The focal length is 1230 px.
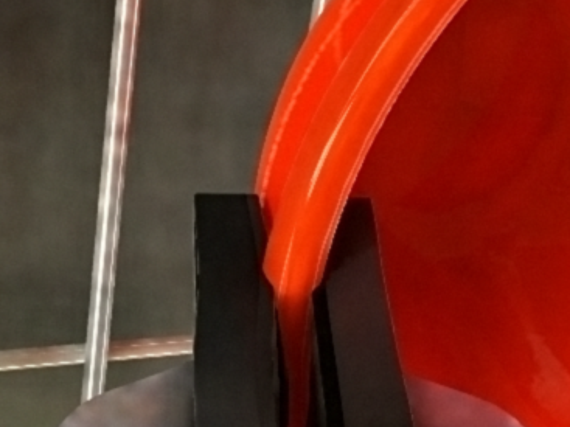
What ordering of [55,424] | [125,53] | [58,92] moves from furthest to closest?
[55,424] > [58,92] > [125,53]

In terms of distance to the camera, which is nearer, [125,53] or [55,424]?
[125,53]

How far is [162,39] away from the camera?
19.8cm

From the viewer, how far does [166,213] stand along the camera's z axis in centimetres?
21.4

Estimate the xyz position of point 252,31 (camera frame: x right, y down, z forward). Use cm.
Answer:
(-0.5, -3.0, 20.4)

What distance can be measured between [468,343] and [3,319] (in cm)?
7.9

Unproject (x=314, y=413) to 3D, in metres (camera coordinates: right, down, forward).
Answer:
(0.003, 0.019, 0.116)

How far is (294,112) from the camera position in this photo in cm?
12.4

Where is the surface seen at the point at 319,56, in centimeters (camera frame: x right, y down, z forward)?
(0.3, -1.6, 12.3)

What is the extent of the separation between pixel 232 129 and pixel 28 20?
0.138 feet

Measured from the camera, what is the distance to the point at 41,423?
225 millimetres

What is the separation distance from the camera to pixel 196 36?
200 millimetres

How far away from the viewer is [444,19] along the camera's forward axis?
4.27 inches

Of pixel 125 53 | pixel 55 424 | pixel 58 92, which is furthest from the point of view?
pixel 55 424

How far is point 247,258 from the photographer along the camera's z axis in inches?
4.63

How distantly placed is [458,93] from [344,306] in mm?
74

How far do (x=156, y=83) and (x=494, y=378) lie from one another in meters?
0.07

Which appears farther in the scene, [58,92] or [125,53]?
[58,92]

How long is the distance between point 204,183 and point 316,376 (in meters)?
0.10

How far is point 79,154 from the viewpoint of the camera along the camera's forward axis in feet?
0.66

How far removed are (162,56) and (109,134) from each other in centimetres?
2.8

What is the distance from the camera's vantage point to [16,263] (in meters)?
0.21
